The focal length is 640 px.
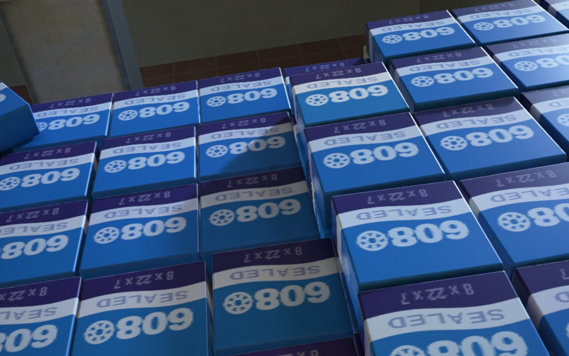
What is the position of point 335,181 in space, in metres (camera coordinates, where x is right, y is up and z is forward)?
(0.015, -0.001, 0.184)

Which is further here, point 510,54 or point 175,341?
point 510,54

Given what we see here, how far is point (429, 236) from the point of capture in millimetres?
161

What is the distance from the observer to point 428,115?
0.207 metres

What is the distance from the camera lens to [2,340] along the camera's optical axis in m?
0.168

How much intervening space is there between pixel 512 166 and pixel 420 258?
0.160ft

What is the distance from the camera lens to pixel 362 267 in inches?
6.06

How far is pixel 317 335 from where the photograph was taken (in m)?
0.160

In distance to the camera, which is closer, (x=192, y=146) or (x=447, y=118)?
(x=447, y=118)

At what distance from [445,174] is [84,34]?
0.640 m

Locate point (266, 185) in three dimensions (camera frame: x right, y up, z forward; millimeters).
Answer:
(-6, -2, 210)

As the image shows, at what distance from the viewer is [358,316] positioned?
0.498 ft

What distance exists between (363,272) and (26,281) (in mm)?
100

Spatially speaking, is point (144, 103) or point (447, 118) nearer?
point (447, 118)

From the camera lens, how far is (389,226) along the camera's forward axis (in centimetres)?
16.6

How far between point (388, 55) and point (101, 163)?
0.373 feet

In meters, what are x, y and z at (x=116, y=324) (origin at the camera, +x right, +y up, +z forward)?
(-0.045, -0.039, 0.169)

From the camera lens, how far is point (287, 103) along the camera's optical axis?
249mm

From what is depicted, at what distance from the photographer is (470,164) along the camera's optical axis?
18.4cm

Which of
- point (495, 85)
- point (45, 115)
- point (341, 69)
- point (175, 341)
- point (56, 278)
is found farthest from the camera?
point (45, 115)

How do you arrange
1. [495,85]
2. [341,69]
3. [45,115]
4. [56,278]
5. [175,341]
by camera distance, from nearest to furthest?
1. [175,341]
2. [56,278]
3. [495,85]
4. [341,69]
5. [45,115]

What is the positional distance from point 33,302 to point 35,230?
0.106ft

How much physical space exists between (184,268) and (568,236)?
0.337ft
